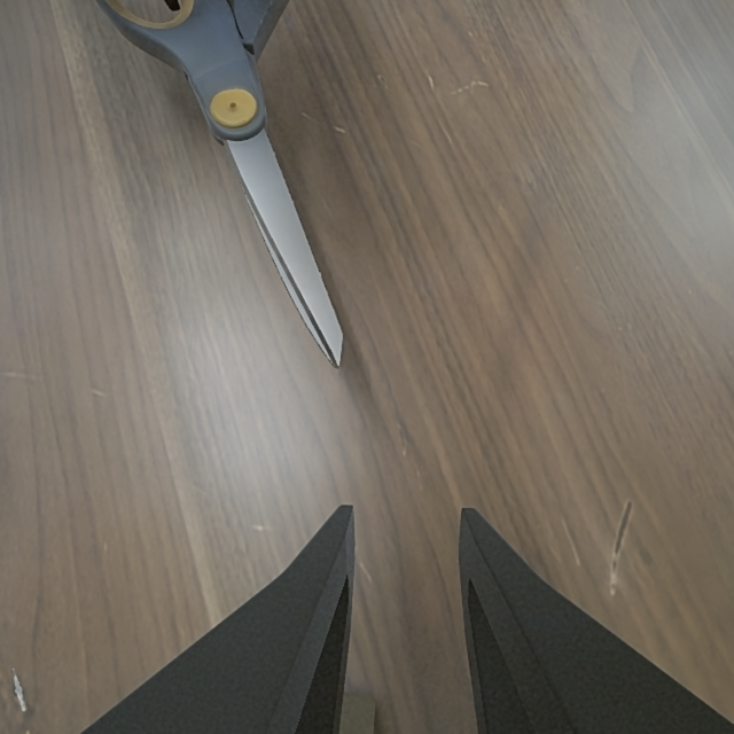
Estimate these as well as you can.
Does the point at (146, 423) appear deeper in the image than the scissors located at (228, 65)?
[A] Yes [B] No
A
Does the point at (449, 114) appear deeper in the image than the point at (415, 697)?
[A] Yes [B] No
A
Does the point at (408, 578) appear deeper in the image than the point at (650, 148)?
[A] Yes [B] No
B
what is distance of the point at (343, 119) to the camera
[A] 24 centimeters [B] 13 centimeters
A
